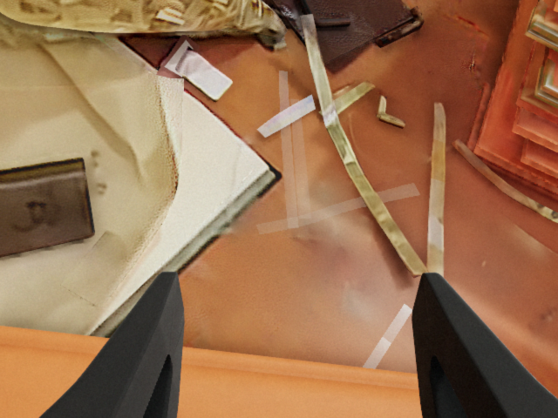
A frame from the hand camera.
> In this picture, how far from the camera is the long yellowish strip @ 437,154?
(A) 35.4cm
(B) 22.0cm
(A)
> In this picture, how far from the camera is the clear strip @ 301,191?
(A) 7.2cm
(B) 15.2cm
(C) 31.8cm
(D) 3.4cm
(C)
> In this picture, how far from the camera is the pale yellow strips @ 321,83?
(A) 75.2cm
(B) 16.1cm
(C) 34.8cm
(C)
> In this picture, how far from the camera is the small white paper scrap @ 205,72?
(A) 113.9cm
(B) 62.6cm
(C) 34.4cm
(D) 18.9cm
(C)
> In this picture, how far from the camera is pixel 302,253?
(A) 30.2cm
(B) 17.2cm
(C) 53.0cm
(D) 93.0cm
(A)
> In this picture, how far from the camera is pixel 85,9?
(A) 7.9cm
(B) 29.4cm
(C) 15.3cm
(B)
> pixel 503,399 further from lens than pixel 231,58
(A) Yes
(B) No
(B)
